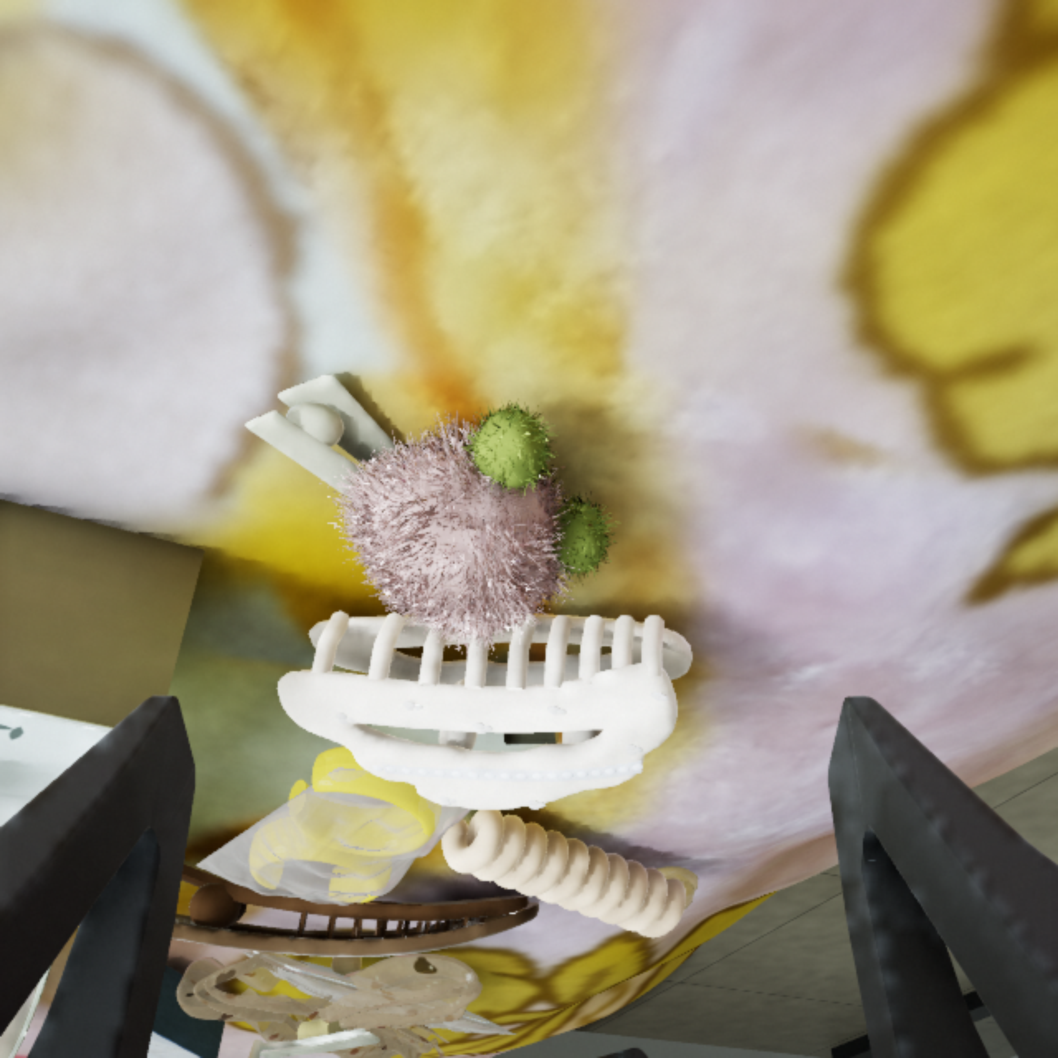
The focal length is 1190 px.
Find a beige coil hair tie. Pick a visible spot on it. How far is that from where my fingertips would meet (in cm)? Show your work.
Where the fingertips would meet: pixel (511, 732), depth ≈ 13.9 cm
Beige coil hair tie: pixel (546, 857), depth ≈ 29.5 cm
Forward = object depth − fingertip depth = 29.5 − 13.9 = 15.6 cm
Right of the fingertips ≈ 0.6 cm
Down from the fingertips ≈ 5.8 cm
Straight-line distance = √(forward² + right² + down²) = √(15.6² + 0.6² + 5.8²) = 16.7 cm
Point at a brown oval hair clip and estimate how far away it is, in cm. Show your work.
Location: (204, 919)
Edge pixels: (190, 902), (494, 934)
Span in pixels = √((494 − 190)² + (934 − 902)²) = 306 px
Physical span ≈ 7.8 cm
Depth = focal length × physical span ÷ span in pixels = 1190 × 7.8 ÷ 306 = 30.3 cm
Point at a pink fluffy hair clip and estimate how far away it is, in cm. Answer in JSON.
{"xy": [447, 561], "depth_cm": 18.5}
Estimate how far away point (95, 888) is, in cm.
11.1
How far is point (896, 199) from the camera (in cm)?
16.1
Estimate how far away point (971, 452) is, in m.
0.197
